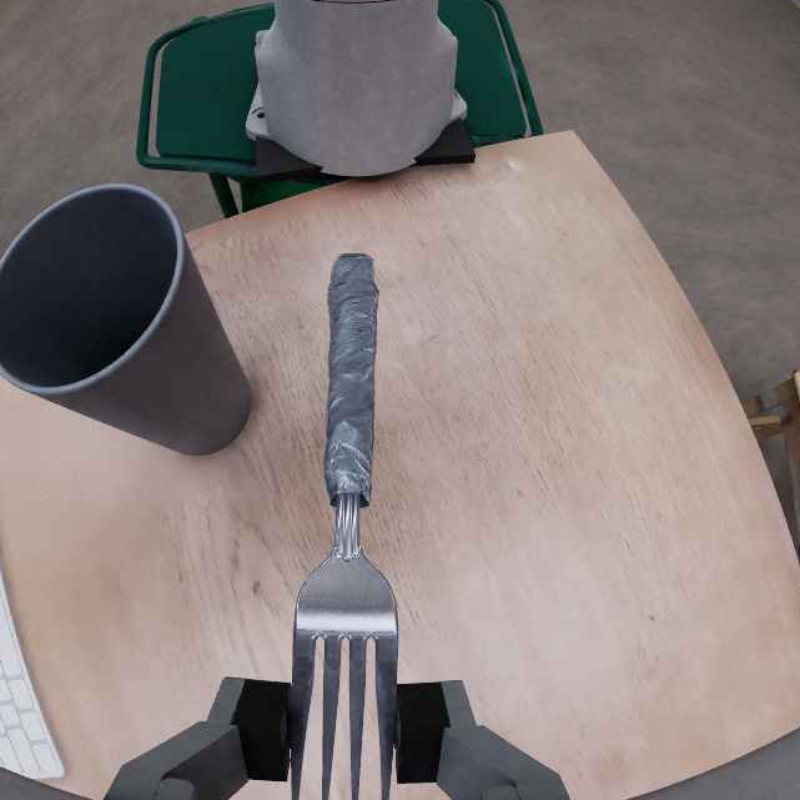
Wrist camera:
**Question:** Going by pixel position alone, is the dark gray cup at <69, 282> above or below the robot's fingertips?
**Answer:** above

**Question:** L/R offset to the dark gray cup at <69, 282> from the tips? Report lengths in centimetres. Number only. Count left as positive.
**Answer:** +12.9

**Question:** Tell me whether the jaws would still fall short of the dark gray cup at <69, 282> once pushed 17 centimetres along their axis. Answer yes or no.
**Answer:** no

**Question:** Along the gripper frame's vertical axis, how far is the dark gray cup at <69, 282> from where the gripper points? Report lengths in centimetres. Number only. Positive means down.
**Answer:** -10.8

